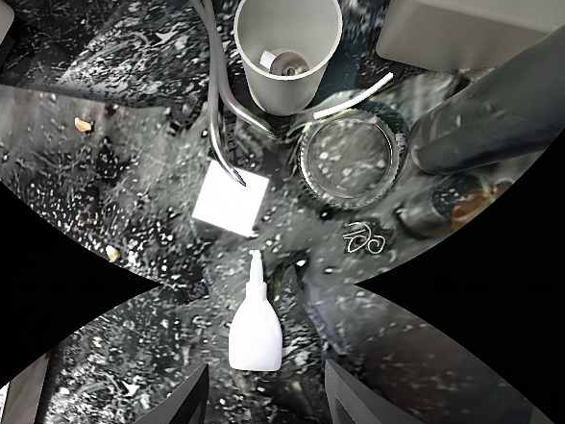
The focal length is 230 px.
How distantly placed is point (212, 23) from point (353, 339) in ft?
0.89

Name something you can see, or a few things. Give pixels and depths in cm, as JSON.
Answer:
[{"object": "crossed grey rods", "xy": [217, 70], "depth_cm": 17.6}, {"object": "white bottle", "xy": [262, 354], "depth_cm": 16.8}, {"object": "thin white curved strip", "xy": [361, 96], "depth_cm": 18.1}]

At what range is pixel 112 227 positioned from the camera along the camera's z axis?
0.588 ft

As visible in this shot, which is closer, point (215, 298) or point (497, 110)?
point (497, 110)

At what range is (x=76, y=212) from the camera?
0.18 meters

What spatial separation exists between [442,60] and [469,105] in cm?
7.2

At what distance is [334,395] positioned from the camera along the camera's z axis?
0.320ft

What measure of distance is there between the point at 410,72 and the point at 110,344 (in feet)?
1.07

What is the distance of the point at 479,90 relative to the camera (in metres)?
0.13

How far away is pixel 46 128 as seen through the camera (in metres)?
0.18

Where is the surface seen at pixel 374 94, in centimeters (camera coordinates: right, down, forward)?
(6.8, -9.1, 19.2)

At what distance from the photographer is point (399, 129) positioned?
193 millimetres

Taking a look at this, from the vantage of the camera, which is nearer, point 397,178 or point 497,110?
point 497,110

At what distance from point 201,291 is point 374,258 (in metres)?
0.14

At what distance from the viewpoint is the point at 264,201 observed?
0.611ft

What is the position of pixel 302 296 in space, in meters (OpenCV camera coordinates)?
(0.013, 0.067, 0.187)

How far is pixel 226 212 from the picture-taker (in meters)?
0.18
